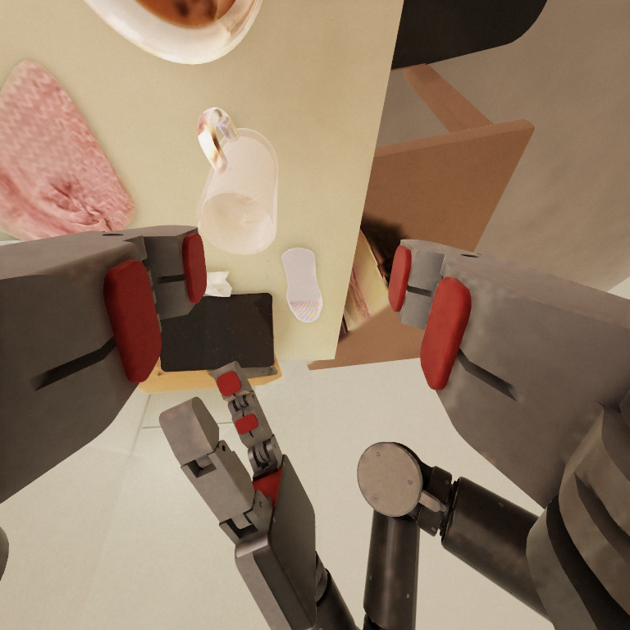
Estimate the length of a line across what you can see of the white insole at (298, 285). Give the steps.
Physical span ≈ 6.4 cm
Edge pixels: (288, 287), (317, 282)
Apparent span = √((317 - 288)² + (287 - 282)²) = 29 px
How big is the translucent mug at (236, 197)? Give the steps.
Physical span ≈ 14.1 cm
Edge pixels: (235, 254), (238, 128)
Apparent span = √((238 - 235)² + (254 - 128)²) = 126 px
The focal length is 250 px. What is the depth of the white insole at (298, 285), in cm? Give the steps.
Depth = focal length · physical span / apparent span = 250 · 6.4 / 29 = 55.2 cm
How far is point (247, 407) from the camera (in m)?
0.361
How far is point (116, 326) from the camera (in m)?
0.057
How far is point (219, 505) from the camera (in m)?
0.244
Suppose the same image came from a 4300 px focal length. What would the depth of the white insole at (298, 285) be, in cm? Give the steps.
Depth = focal length · physical span / apparent span = 4300 · 6.4 / 29 = 949.0 cm
